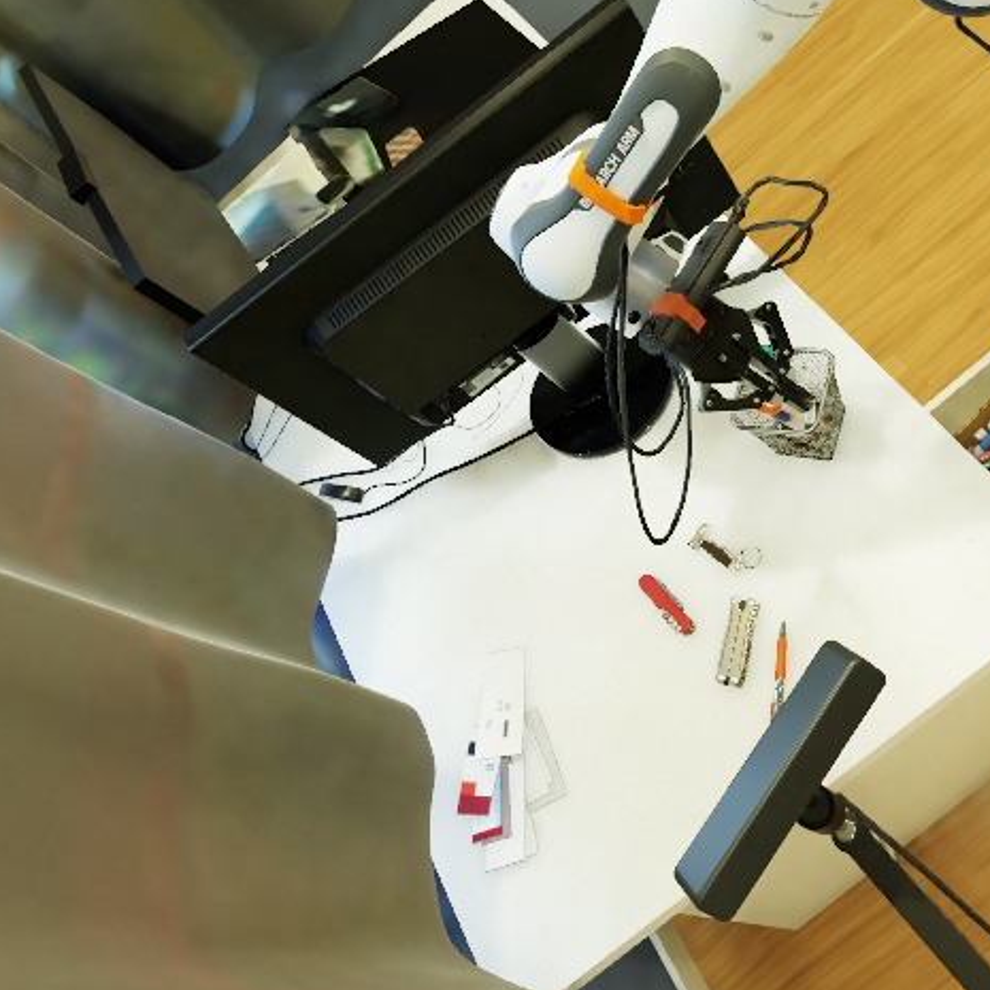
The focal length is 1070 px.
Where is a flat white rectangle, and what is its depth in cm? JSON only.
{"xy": [509, 739], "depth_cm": 121.5}
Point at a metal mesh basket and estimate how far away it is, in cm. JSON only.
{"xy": [831, 414], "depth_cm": 115.6}
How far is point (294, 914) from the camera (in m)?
0.850
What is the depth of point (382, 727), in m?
1.031
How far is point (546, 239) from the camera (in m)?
0.865
